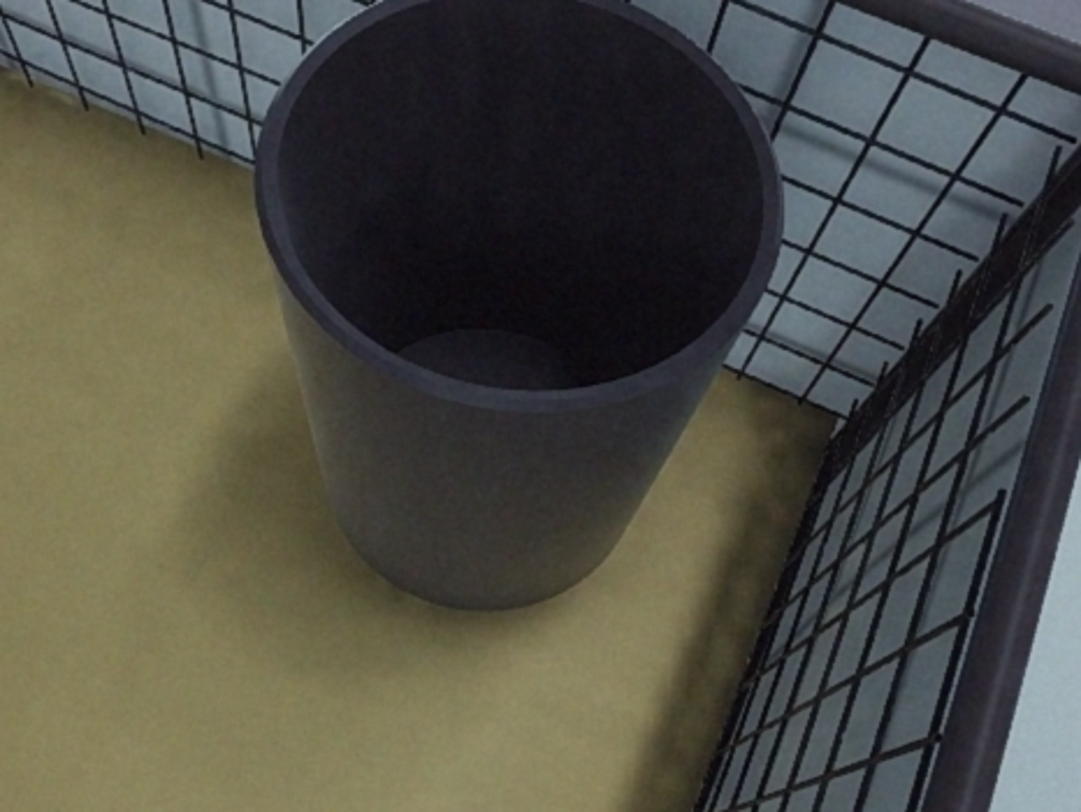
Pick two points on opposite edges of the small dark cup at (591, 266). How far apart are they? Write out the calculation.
Real span ≈ 5.8 cm
Edges: (289, 342), (783, 218)
Span in pixels = √((783 − 289)² + (342 − 218)²) = 509 px
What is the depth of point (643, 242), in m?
0.172
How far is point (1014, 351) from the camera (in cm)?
15.1
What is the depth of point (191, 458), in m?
0.200
